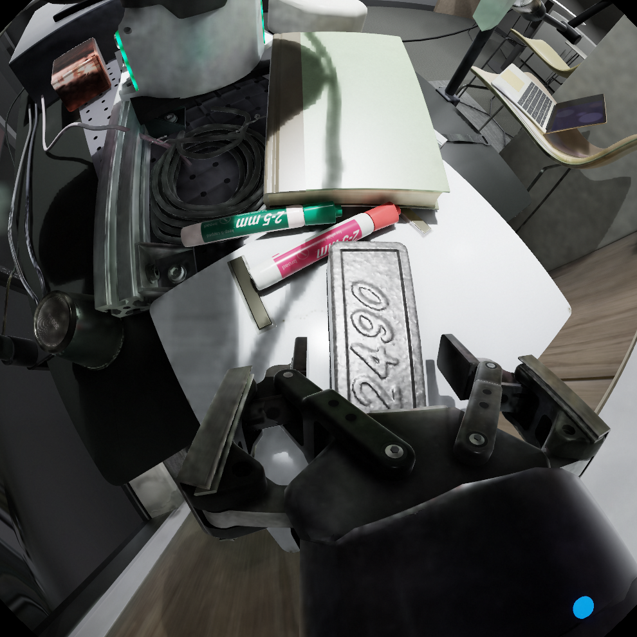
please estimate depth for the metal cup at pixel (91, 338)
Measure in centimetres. approx. 17.9 centimeters
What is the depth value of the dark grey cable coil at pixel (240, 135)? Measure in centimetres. approx. 23.2 centimeters
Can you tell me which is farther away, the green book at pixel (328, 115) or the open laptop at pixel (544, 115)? the open laptop
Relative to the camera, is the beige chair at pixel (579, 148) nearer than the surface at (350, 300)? no
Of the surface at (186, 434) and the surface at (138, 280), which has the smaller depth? the surface at (138, 280)
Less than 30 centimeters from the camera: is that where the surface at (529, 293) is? yes
